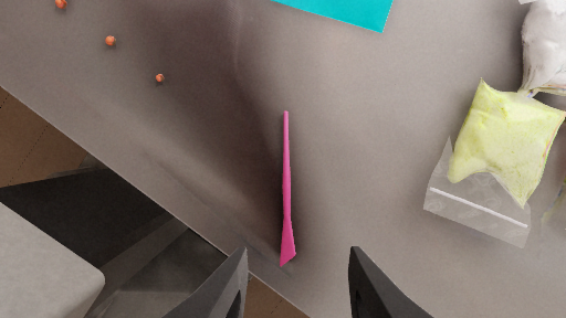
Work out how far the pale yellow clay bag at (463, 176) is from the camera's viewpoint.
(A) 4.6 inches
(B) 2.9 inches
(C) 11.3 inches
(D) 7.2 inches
D
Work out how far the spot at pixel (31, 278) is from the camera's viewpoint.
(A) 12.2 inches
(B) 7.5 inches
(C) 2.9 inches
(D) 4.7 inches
B
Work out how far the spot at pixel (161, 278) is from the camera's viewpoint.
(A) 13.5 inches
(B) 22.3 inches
B
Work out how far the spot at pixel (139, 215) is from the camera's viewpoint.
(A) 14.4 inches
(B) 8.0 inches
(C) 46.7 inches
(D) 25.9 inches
A
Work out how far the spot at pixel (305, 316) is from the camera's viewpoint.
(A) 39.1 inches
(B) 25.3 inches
A
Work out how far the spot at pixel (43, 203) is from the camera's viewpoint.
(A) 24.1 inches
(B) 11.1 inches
B
